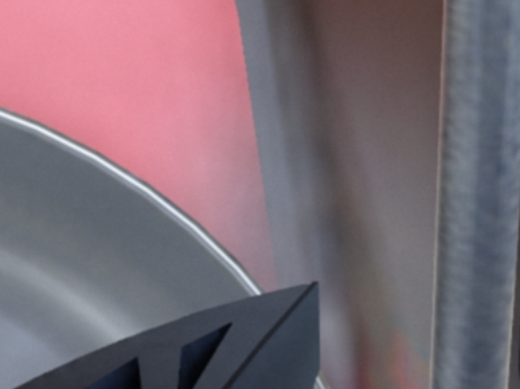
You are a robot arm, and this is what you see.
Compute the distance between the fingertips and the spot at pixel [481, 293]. 41 millimetres.
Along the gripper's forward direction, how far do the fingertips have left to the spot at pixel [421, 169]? I'd say 97 millimetres.
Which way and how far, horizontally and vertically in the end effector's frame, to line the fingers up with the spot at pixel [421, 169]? Shift 1 millimetre left and 11 millimetres down.
